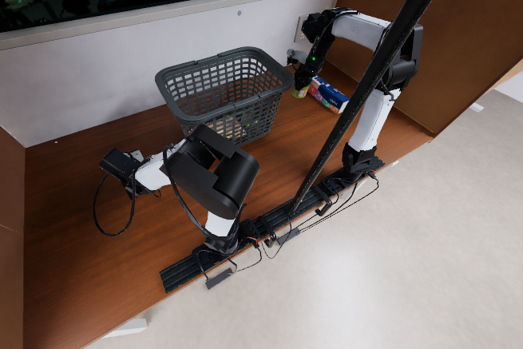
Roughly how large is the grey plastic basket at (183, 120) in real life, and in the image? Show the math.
Physical span ~ 40.7 cm
Edges: (173, 115), (293, 82)
Span in pixels = sqrt((293 - 173)**2 + (115 - 82)**2) = 124 px
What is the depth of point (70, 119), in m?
0.90
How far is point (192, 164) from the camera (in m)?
0.29
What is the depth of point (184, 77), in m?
0.79
